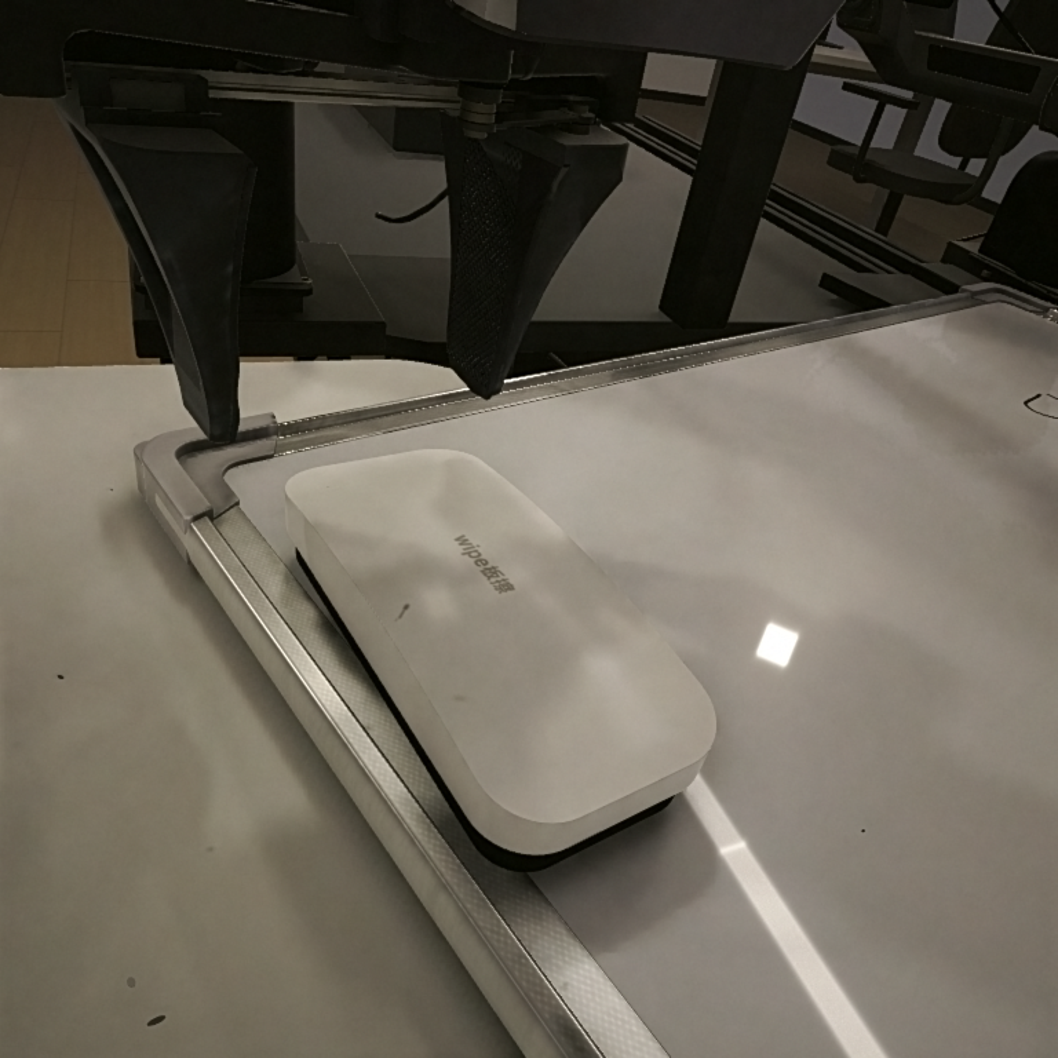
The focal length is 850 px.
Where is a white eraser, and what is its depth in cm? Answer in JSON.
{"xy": [504, 726], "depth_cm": 17.0}
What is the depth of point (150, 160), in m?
0.14
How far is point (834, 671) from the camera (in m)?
0.24
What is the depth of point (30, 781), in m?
0.19
